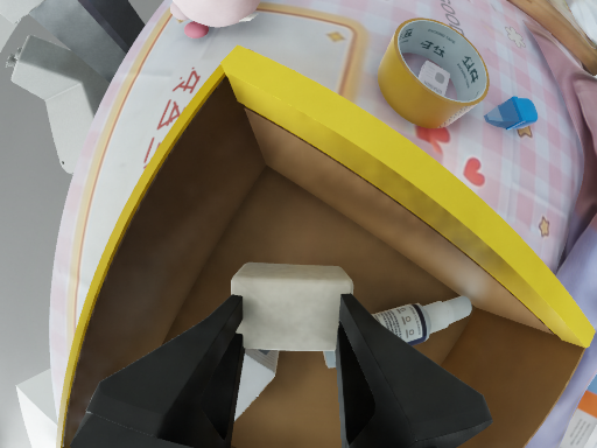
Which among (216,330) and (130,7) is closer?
(216,330)

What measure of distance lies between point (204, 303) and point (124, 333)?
81mm

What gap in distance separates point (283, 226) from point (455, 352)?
17.2 centimetres

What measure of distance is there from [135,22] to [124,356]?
64.9 centimetres

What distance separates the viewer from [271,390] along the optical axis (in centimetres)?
17.9

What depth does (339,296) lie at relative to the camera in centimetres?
9.8

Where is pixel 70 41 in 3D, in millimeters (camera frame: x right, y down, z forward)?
(-449, -359, 298)

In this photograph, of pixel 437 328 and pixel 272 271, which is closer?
pixel 272 271

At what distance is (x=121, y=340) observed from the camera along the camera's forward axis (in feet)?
0.34

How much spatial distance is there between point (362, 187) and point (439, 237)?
0.04 meters

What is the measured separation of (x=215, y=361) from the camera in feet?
0.21

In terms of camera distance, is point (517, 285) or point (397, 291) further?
point (397, 291)

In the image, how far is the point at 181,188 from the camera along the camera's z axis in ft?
0.30

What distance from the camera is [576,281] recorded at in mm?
155

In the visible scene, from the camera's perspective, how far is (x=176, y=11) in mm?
160

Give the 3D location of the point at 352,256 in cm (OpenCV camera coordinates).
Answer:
(3.8, 2.2, 18.4)

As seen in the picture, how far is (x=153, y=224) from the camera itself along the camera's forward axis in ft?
0.28
